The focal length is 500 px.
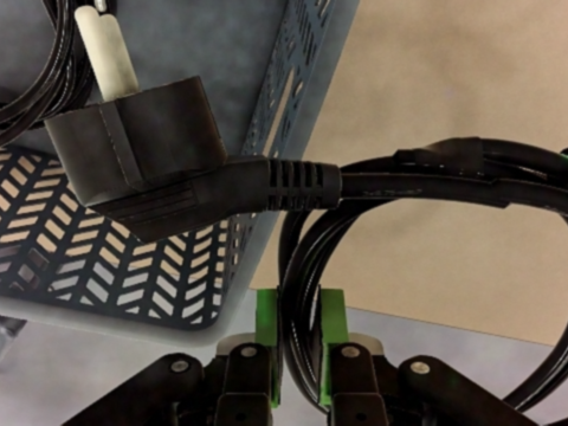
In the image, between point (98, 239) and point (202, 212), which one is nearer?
point (202, 212)

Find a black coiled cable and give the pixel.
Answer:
(135, 155)

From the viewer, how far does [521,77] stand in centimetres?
31.0

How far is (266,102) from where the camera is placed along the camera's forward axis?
0.903ft

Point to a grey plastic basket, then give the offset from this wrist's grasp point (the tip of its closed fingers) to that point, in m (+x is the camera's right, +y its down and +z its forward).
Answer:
(260, 225), offset (-0.015, -0.032, 0.037)

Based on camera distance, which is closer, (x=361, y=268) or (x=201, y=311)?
(x=201, y=311)

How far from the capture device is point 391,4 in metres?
0.28

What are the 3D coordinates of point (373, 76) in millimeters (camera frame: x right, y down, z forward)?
(56, -86, 313)

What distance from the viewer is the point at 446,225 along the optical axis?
1.271ft

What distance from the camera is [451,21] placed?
0.29 metres

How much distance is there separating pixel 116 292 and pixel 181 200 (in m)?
0.18

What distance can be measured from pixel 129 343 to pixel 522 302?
178.0cm

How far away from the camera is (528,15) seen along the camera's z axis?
0.941 feet

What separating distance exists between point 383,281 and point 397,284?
0.01 metres

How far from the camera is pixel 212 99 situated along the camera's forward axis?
31.9 cm

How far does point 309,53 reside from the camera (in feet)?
0.64

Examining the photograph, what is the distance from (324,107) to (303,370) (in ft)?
0.62

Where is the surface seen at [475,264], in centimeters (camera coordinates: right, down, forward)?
(15.9, 4.3, 41.3)

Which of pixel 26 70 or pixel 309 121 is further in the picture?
pixel 26 70
